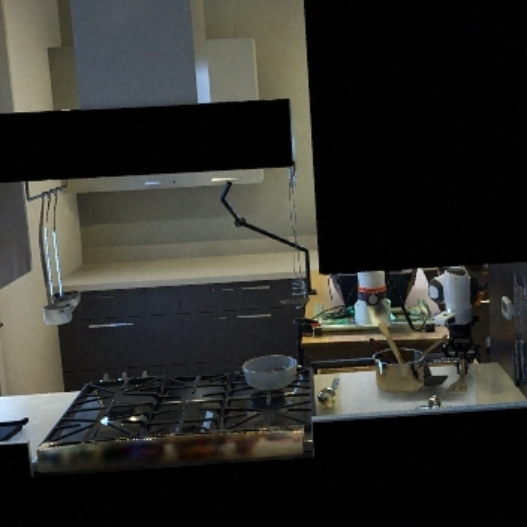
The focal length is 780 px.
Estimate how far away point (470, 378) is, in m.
2.656
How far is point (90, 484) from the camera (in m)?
2.097
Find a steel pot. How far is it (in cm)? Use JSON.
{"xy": [397, 379], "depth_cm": 252.5}
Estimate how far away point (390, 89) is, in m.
1.995
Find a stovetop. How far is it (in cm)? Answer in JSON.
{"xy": [222, 404], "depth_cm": 245.0}
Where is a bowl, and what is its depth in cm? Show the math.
Location: (262, 378)
Edge pixels: (244, 372), (296, 372)
Size in pixels = 296 - 244 = 52 px
True size ~ 16.8 cm
Distance = focal length * true size / size in pixels = 780 * 16.8 / 52 = 252.0 cm
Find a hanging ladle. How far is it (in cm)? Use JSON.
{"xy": [56, 316], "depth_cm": 220.6}
